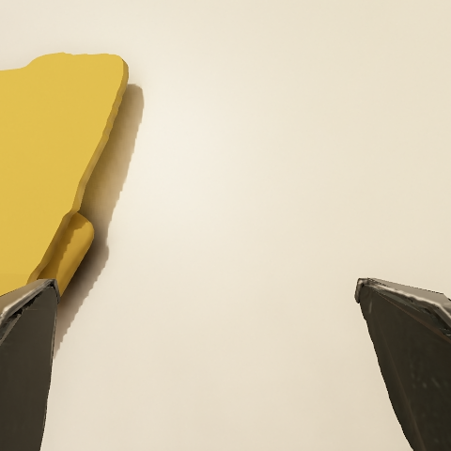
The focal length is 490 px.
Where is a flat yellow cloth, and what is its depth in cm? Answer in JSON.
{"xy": [81, 234], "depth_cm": 20.6}
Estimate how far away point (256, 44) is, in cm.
23.0
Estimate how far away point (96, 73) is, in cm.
23.3
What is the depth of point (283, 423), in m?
0.169
